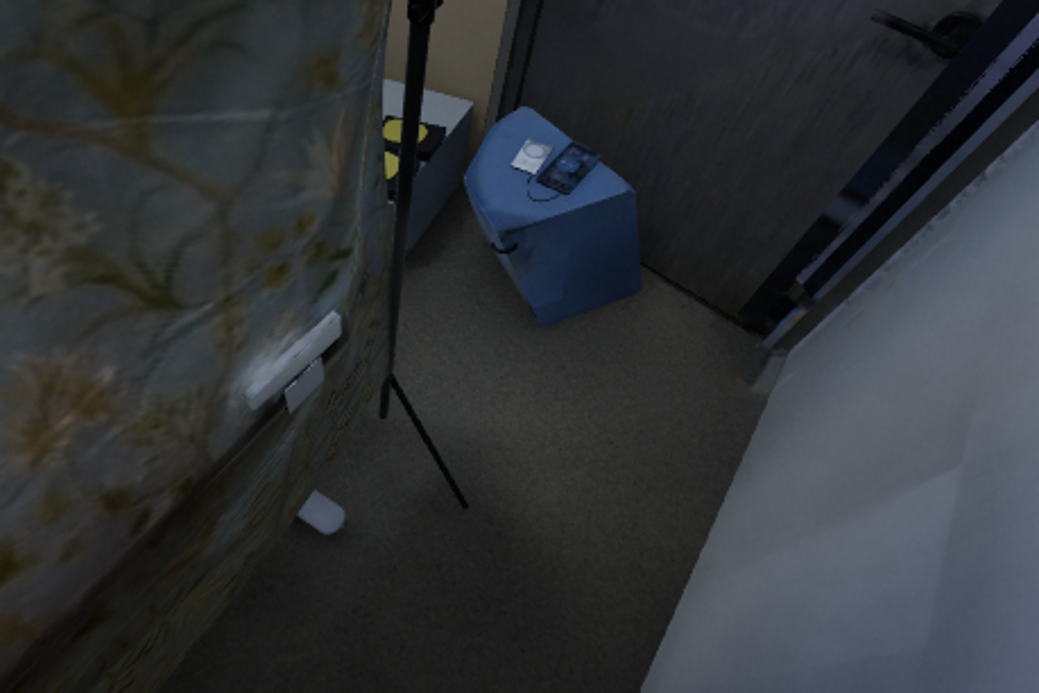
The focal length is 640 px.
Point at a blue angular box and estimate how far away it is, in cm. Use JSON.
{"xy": [567, 238], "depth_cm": 164.1}
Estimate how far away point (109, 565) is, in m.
0.601
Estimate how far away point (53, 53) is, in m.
0.395
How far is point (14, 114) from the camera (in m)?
0.395
